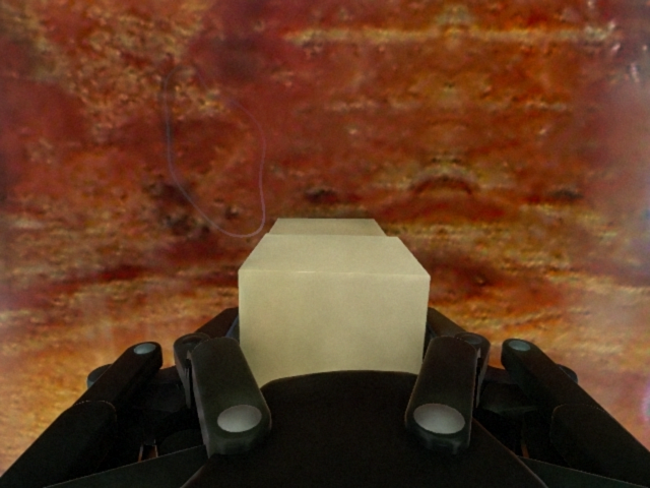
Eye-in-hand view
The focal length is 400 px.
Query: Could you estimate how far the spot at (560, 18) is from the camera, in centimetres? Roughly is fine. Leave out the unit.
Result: 23
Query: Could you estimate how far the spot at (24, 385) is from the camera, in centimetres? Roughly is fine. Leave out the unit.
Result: 28
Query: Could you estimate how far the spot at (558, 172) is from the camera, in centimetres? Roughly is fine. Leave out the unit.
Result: 24
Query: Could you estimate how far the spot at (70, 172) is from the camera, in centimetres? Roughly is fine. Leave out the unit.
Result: 24
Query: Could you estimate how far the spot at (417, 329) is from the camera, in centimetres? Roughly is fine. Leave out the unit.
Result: 13
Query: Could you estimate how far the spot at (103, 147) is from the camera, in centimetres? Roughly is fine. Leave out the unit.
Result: 24
